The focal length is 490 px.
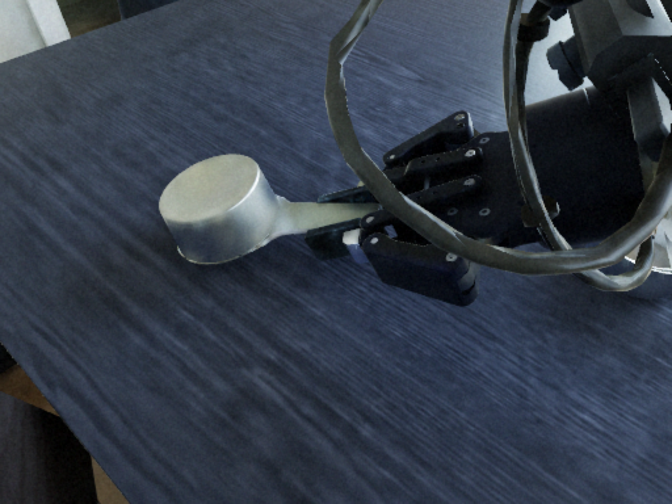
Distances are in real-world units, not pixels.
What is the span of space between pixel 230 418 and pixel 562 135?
0.206 m

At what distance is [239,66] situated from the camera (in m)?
0.494

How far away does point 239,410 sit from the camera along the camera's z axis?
24.9 cm

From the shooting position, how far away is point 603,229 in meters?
0.221

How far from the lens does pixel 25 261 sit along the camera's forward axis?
1.032 feet

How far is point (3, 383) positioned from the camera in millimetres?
1077

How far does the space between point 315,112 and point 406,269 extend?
245 millimetres

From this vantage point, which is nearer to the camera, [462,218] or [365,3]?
[365,3]

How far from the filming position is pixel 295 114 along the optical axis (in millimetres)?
434

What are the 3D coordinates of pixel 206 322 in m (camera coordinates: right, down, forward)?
(-0.075, 0.041, 0.285)

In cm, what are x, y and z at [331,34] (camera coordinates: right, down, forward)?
(-0.5, -24.3, 54.5)

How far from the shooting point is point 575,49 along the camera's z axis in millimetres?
168

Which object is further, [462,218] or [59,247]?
[59,247]

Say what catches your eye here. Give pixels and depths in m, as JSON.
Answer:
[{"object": "metal measuring cup", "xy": [202, 211], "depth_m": 0.283}]

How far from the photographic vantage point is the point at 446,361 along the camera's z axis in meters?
0.269

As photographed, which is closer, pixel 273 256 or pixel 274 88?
pixel 273 256

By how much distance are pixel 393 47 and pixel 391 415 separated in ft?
1.350
